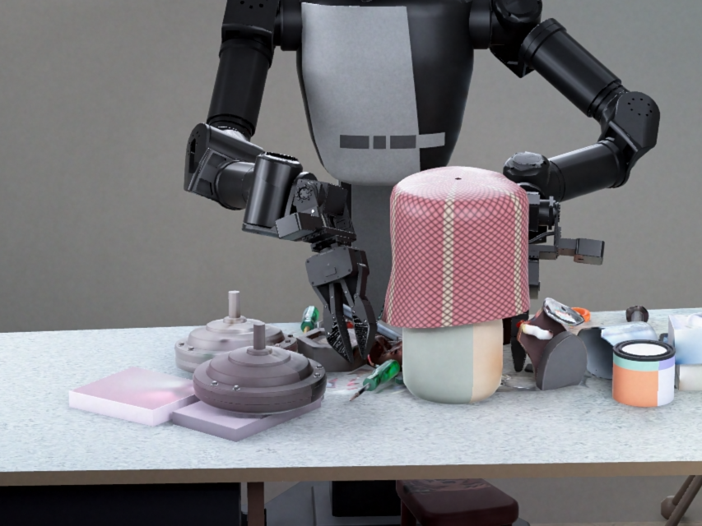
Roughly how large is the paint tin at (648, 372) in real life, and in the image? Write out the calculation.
Actual span ≈ 9.2 cm
Endpoints: (613, 372), (674, 373)
Apparent span = sqrt((674 - 613)^2 + (373 - 372)^2) = 61 px
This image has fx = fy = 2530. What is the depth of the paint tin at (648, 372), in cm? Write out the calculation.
Depth = focal length * actual span / apparent span = 2530 * 9.2 / 61 = 381.6 cm
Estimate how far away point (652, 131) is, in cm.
420.1
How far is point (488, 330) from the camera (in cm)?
379.6
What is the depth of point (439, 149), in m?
4.390
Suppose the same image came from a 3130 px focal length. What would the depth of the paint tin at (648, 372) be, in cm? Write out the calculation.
Depth = focal length * actual span / apparent span = 3130 * 9.2 / 61 = 472.1 cm
